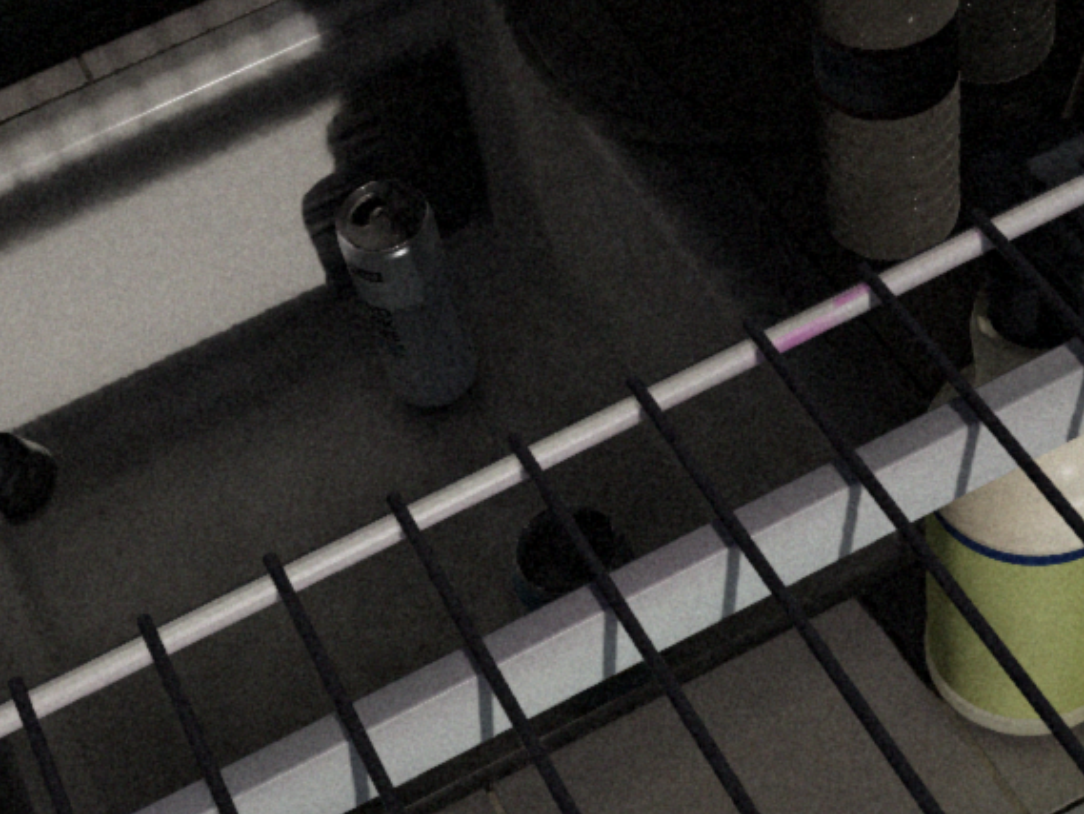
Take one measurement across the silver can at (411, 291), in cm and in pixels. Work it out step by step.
Physical size ~ 5.6 cm
Opposite edges: (362, 308), (452, 278)
Size in pixels = sqrt((452 - 362)**2 + (308 - 278)**2) = 95 px
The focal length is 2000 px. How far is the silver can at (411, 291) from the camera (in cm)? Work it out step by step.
Depth = focal length * physical size / size in pixels = 2000 * 5.6 / 95 = 117.9 cm
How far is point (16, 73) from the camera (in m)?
1.38
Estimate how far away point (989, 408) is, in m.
0.36
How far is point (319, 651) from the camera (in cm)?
35.4
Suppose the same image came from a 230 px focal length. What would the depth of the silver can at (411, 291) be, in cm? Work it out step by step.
Depth = focal length * physical size / size in pixels = 230 * 5.6 / 95 = 13.6 cm
